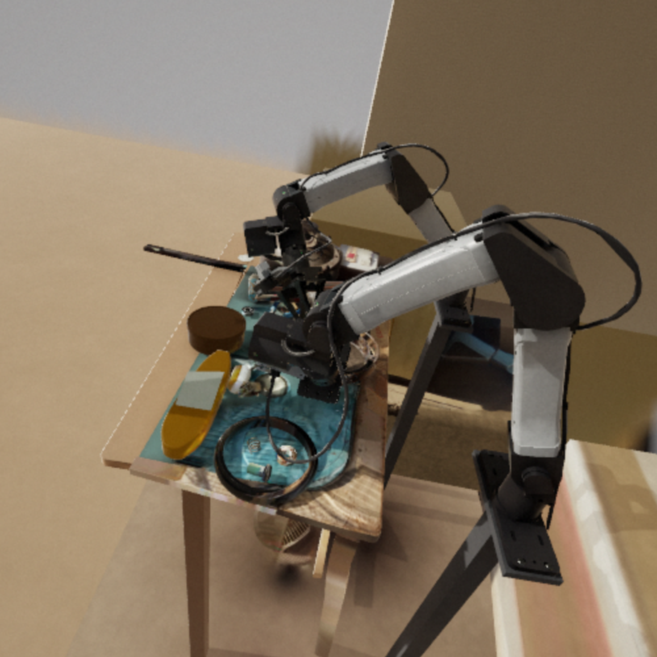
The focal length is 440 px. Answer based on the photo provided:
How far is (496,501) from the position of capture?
2.162 ft

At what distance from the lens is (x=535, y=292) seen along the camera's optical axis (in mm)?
445

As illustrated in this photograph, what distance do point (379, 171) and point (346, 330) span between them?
465 millimetres

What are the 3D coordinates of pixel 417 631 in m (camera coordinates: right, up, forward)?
(0.187, -0.639, 0.911)

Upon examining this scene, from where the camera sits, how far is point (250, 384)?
752 mm

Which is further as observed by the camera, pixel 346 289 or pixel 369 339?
pixel 369 339

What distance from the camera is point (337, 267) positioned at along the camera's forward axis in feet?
3.838

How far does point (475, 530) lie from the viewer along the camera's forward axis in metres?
0.739

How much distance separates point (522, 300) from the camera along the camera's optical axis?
0.452 m

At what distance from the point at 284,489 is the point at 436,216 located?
662mm

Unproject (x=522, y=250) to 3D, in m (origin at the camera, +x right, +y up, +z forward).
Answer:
(0.185, 0.074, 0.427)

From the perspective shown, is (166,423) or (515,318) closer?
(515,318)

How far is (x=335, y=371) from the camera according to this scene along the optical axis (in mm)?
594

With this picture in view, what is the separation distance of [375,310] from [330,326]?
0.057m

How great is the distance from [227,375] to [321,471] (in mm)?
240

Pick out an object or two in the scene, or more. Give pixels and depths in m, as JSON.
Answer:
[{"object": "flat light-grey square", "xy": [197, 393], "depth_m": 0.713}, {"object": "brown round tub", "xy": [201, 327], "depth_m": 0.849}, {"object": "black metal bar", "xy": [149, 249], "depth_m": 1.142}, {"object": "yellow plastic case", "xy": [189, 427], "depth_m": 0.666}, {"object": "black ring", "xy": [305, 482], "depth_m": 0.640}]

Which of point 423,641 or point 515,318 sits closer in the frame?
point 515,318

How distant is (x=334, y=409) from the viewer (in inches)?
31.38
